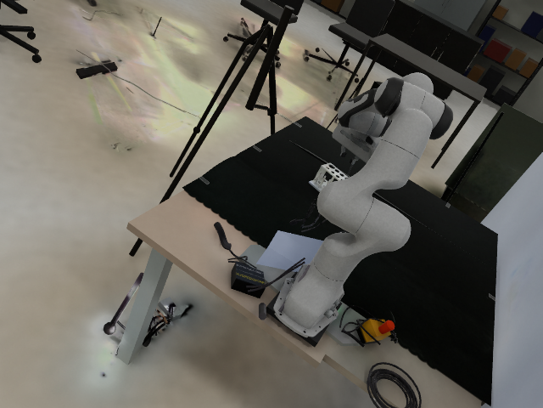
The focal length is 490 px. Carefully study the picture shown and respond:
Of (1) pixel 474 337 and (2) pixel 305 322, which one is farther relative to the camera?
(1) pixel 474 337

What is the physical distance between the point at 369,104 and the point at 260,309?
0.711 m

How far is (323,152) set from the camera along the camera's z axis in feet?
7.664

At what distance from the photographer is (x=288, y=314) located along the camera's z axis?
1347mm

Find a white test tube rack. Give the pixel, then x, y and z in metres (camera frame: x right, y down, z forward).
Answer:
(321, 181), at (0.210, -0.093, 2.022)

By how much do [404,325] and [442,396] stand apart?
9.61 inches

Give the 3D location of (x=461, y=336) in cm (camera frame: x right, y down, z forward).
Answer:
(64.1, 44.6, 164.6)

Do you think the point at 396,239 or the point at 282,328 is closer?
the point at 396,239

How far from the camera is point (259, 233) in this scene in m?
1.660

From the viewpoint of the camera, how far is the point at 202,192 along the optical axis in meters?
1.716

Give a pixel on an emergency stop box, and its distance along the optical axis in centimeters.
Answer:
(380, 330), 140.2 centimeters

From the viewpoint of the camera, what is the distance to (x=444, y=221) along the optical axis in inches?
88.93

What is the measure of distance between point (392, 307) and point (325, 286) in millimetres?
396

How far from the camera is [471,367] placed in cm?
154.2

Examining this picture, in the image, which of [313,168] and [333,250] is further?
[313,168]

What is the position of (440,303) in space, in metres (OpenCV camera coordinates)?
(0.606, 0.357, 1.745)

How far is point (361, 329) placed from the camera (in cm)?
142.7

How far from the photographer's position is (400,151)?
3.942 ft

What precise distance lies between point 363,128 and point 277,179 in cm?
44.7
